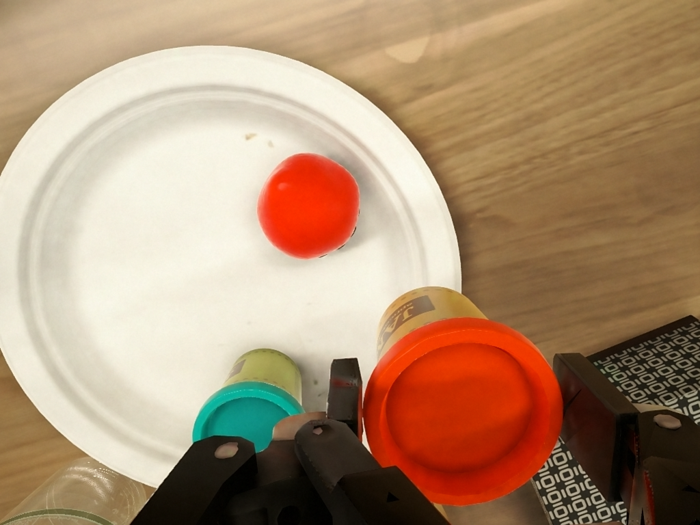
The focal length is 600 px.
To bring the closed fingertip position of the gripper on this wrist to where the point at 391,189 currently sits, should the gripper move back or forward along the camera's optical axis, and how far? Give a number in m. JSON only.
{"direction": "forward", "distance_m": 0.099}

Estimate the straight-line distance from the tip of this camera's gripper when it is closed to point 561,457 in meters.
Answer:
0.12

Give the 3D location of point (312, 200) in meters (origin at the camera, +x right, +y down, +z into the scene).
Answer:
(-0.015, -0.025, 0.241)

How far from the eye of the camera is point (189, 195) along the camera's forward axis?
284mm

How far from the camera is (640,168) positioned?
11.21 inches

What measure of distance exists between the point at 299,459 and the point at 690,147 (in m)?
0.25

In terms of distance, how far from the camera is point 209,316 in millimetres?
301

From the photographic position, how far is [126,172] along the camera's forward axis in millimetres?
280

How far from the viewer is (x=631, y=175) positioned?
0.28 metres

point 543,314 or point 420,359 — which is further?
point 543,314

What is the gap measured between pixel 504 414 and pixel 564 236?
158mm

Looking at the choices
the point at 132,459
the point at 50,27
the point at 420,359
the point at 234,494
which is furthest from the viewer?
the point at 132,459

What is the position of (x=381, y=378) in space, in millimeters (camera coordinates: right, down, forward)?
(8, 29, 149)

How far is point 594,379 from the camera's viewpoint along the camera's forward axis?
0.15 meters

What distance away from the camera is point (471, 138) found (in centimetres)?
28.0

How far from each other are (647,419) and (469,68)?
0.625 feet

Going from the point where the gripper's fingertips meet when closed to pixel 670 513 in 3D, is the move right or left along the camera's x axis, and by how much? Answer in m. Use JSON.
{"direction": "right", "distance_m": 0.018}

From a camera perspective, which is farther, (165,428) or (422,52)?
(165,428)

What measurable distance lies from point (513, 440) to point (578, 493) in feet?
0.43

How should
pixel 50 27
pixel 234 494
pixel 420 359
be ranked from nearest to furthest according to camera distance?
1. pixel 234 494
2. pixel 420 359
3. pixel 50 27

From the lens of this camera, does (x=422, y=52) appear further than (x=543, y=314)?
No

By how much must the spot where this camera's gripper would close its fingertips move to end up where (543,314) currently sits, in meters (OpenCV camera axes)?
(0.069, -0.007, 0.134)

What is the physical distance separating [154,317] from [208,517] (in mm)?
216

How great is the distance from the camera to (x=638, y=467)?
0.11 meters

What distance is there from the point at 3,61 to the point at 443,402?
24.5 cm

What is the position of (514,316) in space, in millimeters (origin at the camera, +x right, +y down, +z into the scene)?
(83, 27, 305)

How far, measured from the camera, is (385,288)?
0.979ft
